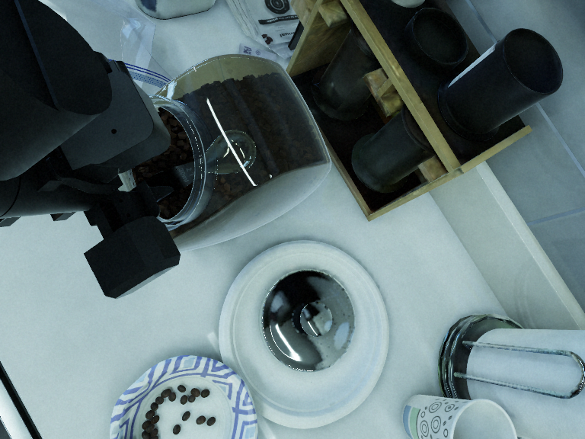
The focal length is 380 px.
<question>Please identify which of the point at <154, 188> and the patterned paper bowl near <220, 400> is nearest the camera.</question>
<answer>point at <154, 188></answer>
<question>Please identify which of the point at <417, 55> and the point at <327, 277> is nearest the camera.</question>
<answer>point at <417, 55></answer>
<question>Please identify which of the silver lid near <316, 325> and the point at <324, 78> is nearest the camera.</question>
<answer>silver lid near <316, 325></answer>
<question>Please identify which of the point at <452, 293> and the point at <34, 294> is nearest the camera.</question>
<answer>point at <34, 294></answer>
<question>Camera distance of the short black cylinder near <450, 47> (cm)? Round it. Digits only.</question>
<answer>43</answer>
